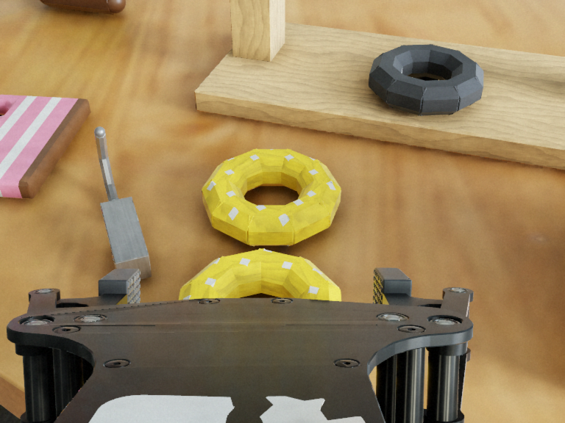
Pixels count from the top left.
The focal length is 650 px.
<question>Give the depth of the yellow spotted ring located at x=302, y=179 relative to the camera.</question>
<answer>~26.7 cm.</answer>
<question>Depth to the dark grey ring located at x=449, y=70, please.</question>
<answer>~32.1 cm.</answer>
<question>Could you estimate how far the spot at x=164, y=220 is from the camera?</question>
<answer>~26.6 cm.</answer>
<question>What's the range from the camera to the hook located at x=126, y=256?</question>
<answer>~22.9 cm.</answer>
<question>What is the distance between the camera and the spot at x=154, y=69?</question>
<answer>~37.2 cm.</answer>
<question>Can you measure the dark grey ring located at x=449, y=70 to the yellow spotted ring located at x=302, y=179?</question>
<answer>~10.8 cm.</answer>
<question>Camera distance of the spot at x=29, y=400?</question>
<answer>~12.6 cm.</answer>
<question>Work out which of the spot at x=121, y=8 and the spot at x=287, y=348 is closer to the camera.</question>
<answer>The spot at x=287, y=348.</answer>
